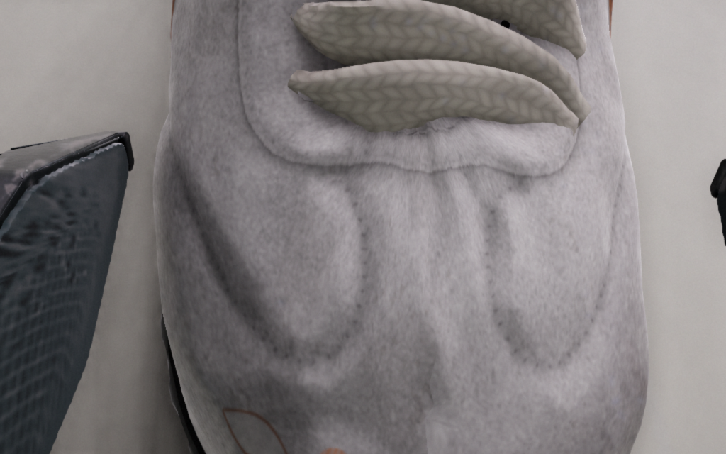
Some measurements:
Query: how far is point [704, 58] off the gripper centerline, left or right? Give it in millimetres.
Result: right: 62 mm
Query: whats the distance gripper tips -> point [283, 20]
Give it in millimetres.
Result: 27 mm
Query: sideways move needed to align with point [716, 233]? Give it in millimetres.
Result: right: 58 mm
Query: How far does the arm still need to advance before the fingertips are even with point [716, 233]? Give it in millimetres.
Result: 21 mm
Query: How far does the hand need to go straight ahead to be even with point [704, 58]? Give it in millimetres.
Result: 55 mm
